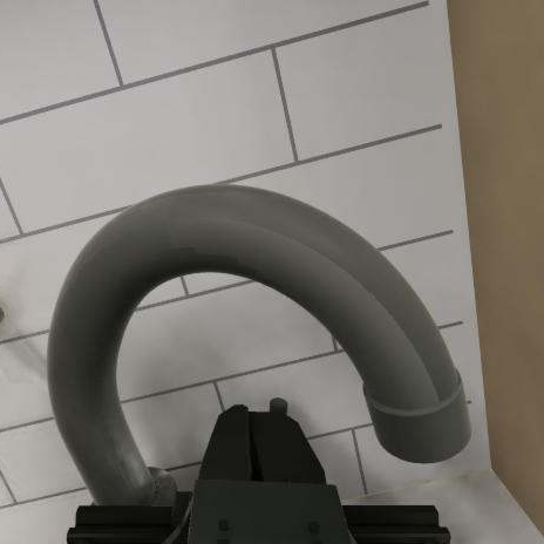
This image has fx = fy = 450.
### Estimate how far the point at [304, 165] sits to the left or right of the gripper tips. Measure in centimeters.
1.9 cm to the right

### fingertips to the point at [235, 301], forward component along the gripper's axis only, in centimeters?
1.9 cm

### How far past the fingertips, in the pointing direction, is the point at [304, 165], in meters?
0.018 m

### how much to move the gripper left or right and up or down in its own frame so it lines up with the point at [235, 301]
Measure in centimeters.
0.5 cm to the left and 4.4 cm up

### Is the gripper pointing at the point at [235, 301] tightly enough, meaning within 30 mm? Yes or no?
no

